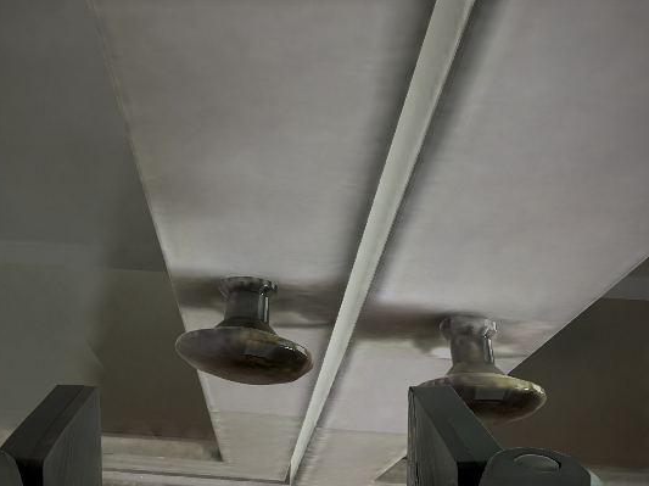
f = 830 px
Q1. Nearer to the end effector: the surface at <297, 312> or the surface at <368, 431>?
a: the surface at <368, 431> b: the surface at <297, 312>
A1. b

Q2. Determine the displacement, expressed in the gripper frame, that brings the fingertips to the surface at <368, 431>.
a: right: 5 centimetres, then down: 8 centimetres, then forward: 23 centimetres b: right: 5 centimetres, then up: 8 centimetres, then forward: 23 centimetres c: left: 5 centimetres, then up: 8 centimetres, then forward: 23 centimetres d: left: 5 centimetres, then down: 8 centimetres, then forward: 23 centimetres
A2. a

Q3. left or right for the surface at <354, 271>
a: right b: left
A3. a

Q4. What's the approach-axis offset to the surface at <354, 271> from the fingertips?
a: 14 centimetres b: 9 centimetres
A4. b

